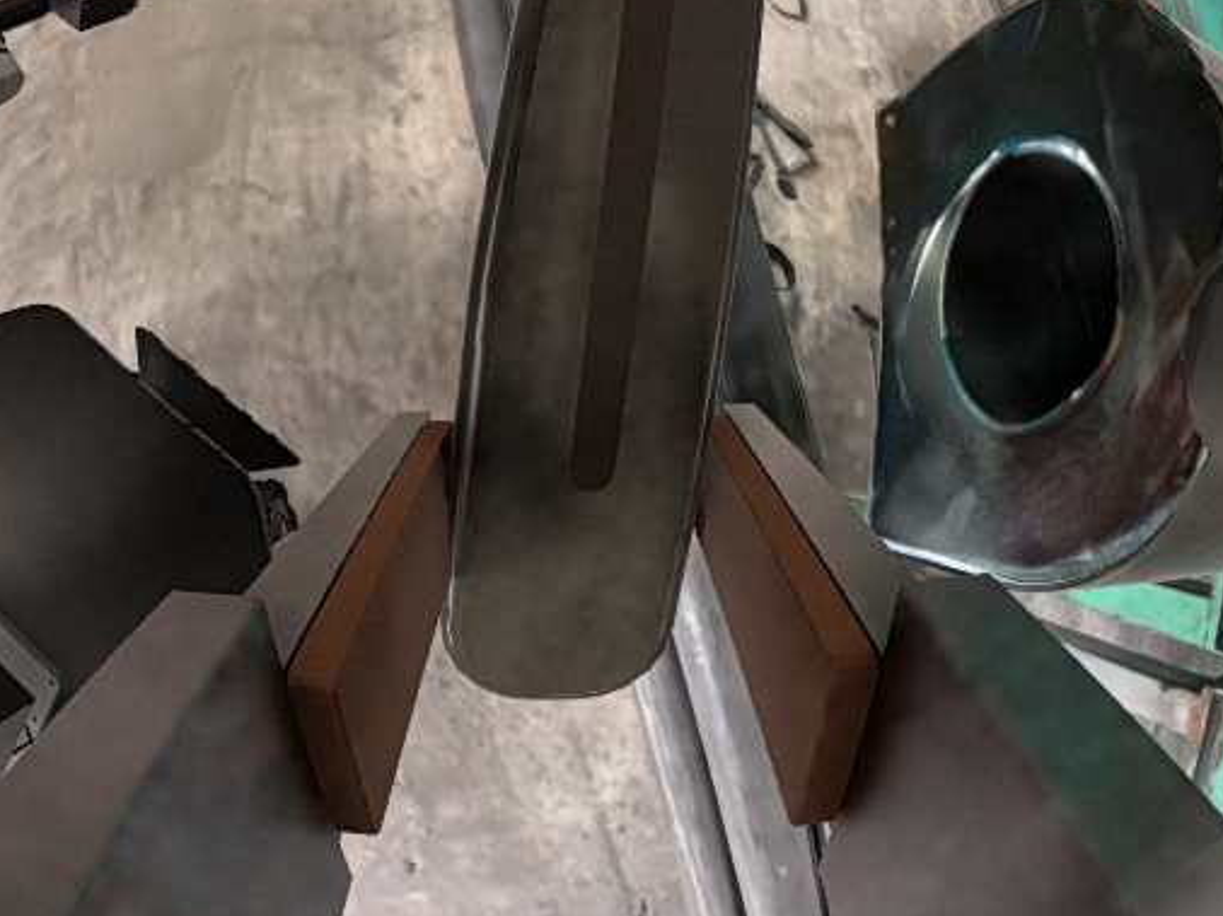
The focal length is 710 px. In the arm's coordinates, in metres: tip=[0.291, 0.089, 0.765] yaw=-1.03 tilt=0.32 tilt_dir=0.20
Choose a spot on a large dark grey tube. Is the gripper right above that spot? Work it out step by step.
Large dark grey tube: pixel (1009, 441)
Going straight down, the gripper lands at: (502, 409)
Offset right in the image ≈ 0.112 m
Offset up in the image ≈ -0.003 m
Image right, in the arm's axes = (cos(yaw), sin(yaw)) = (cos(-1.03), sin(-1.03)) = (0.515, -0.857)
Image up, in the arm's axes = (-sin(yaw), cos(yaw)) = (0.857, 0.515)
Move = offset right * image right + offset up * image up = 0.112 * (0.515, -0.857) + (-0.003) * (0.857, 0.515) = (0.055, -0.098) m
Target = tip + move = (0.291, 0.089) + (0.055, -0.098) = (0.346, -0.009) m
Length of the move = sqrt(0.055^2 + (-0.098)^2) = 0.112 m
Lined up (within 0.02 m)? 0.112 >= 0.02, so no
